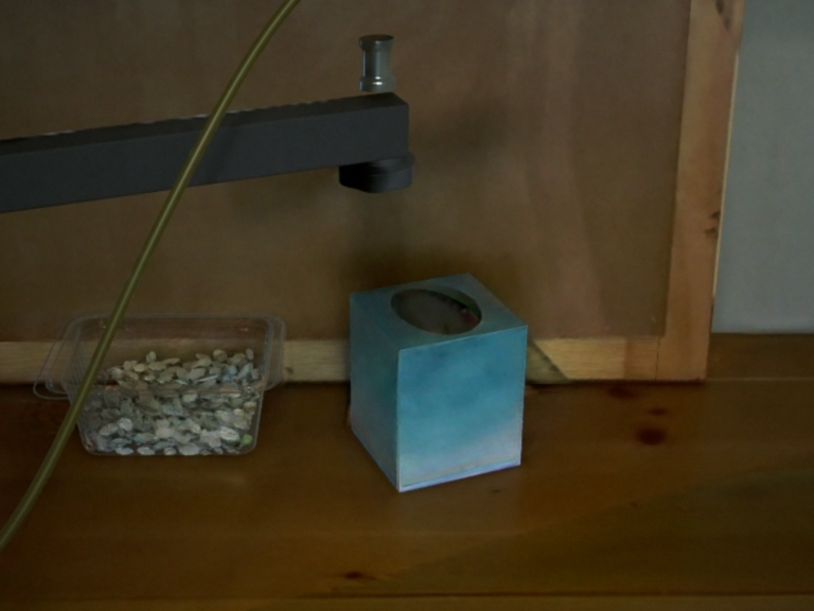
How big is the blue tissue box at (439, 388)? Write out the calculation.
True size ~ 17.2 cm
Opposite edges: (438, 277), (440, 482)
Size in pixels = sqrt((440 - 438)**2 + (482 - 277)**2) = 205 px
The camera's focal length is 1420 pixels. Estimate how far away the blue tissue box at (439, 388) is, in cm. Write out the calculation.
Distance = focal length * true size / size in pixels = 1420 * 17.2 / 205 = 119.1 cm
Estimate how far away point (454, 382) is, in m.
1.121
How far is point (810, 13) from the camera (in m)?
1.272
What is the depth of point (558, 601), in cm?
102.1
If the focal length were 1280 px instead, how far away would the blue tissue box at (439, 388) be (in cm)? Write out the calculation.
Distance = focal length * true size / size in pixels = 1280 * 17.2 / 205 = 107.4 cm
